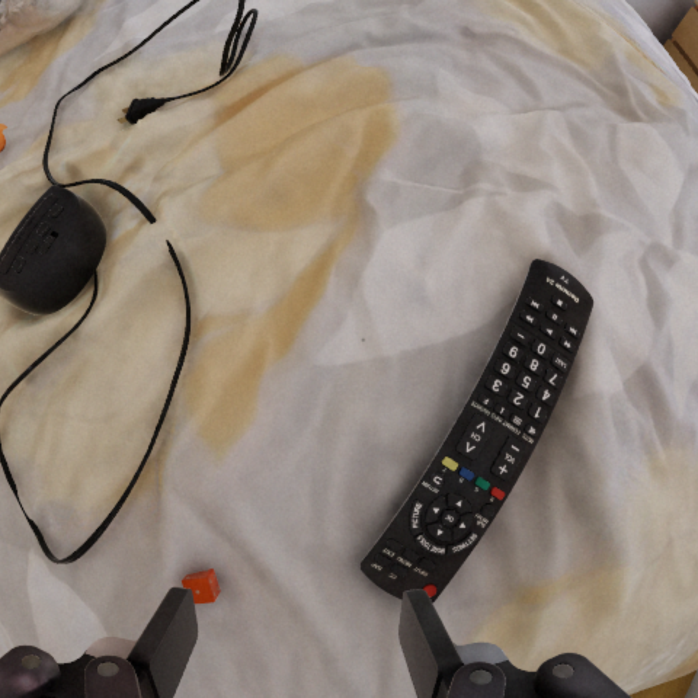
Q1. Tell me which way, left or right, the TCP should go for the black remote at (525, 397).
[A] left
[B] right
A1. [B] right

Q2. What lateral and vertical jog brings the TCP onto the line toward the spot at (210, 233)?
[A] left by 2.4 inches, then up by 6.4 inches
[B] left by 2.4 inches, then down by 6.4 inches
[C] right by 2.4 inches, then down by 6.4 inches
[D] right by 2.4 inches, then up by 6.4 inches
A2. [A] left by 2.4 inches, then up by 6.4 inches

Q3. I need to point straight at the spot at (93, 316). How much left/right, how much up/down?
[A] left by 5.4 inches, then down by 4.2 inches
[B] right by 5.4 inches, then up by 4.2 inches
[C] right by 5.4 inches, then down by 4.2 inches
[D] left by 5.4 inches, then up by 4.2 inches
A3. [D] left by 5.4 inches, then up by 4.2 inches

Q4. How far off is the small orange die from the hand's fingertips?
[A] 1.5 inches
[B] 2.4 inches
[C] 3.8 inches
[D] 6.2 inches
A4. [C] 3.8 inches

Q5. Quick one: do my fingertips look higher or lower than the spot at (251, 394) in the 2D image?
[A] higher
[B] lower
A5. [B] lower

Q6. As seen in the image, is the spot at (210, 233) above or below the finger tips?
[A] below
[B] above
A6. [B] above

